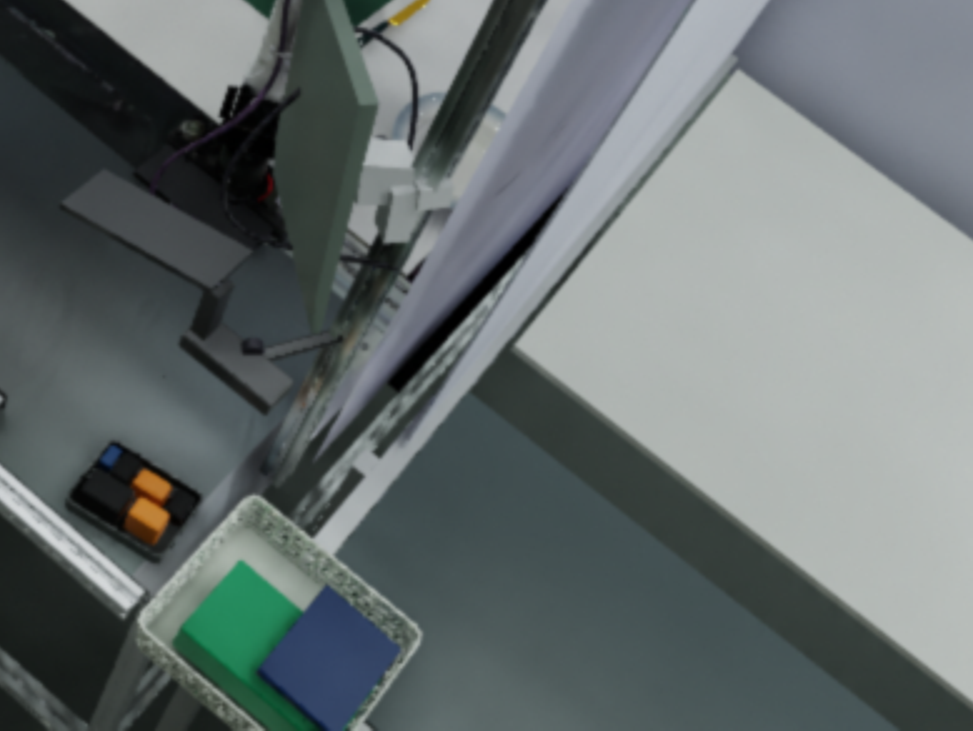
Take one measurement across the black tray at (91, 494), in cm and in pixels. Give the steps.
Actual span ≈ 12.5 cm
Edges: (85, 470), (182, 531)
Span in the image = √((182 - 85)² + (531 - 470)²) = 115 px
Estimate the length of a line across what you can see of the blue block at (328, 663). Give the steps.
Actual span ≈ 12.0 cm
Edges: (292, 707), (365, 618)
Span in the image = √((365 - 292)² + (707 - 618)²) = 115 px
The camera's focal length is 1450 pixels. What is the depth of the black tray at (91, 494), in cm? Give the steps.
Distance from the camera = focal length × actual span / span in the image = 1450 × 12.5 / 115 = 157.6 cm
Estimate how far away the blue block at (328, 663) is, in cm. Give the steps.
Distance from the camera = focal length × actual span / span in the image = 1450 × 12.0 / 115 = 151.3 cm
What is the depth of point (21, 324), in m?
1.675
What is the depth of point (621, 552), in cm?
176.3
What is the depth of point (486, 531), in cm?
171.9
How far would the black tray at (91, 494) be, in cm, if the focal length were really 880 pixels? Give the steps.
Distance from the camera = focal length × actual span / span in the image = 880 × 12.5 / 115 = 95.7 cm
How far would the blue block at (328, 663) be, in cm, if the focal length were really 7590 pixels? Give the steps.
Distance from the camera = focal length × actual span / span in the image = 7590 × 12.0 / 115 = 792.0 cm
